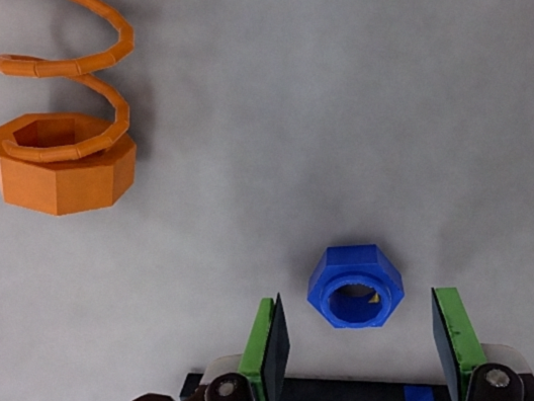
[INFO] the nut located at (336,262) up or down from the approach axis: up
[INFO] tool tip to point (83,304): 0.131 m
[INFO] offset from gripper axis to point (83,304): 0.128 m left / 0.021 m down
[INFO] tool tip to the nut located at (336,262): 0.019 m
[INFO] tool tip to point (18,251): 0.149 m
